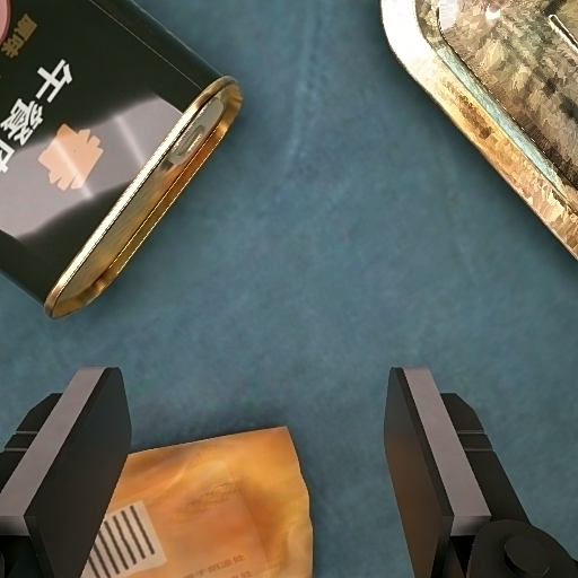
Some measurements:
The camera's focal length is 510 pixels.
Prompt: Quick one: depth of the spot at pixel x=473, y=464? Use a full sentence.
Response: The distance between the lens and the spot at pixel x=473, y=464 is 83 mm.

Prompt: Report the depth value at the spot at pixel x=0, y=483. Use a full sentence.
Response: Relative to the camera, the spot at pixel x=0, y=483 sits at a depth of 80 mm.

Prompt: The spot at pixel x=558, y=24 is how far from the spot at pixel x=473, y=464? Use a full sentence.
Response: Between the spot at pixel x=473, y=464 and the spot at pixel x=558, y=24, the distance is 181 mm.

